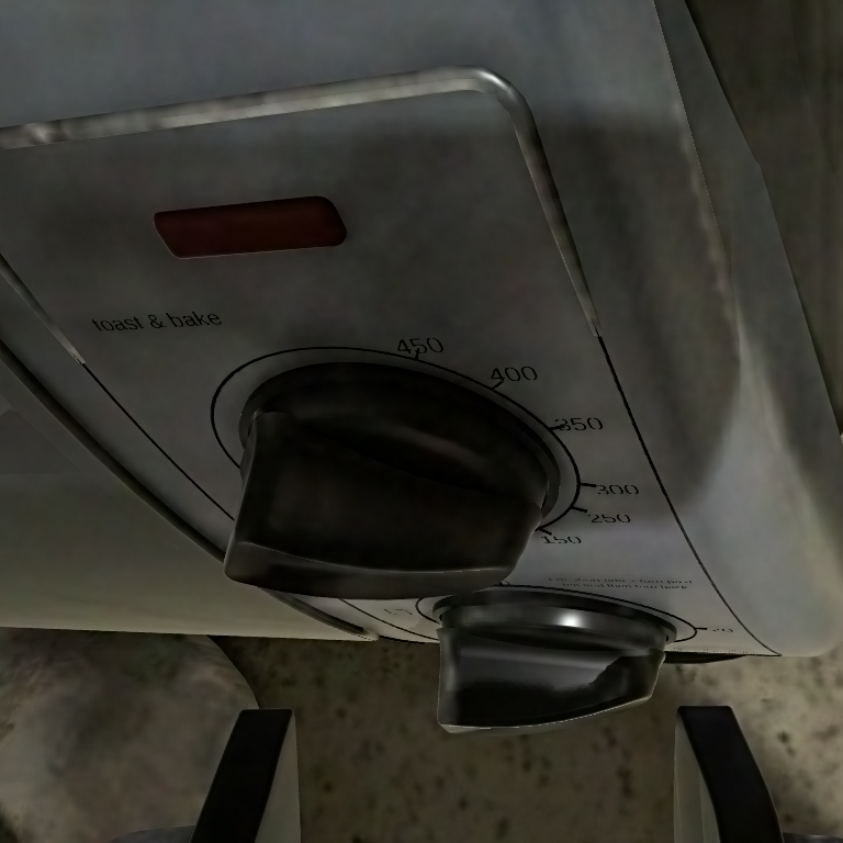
* **the surface at column 587, row 734 side relative to gripper (left/right):** right
* **the surface at column 395, row 731 left or right of hand:** left
* **fingertip plane to the surface at column 395, row 731:** 104 millimetres
* **camera depth of the surface at column 587, row 734:** 277 millimetres
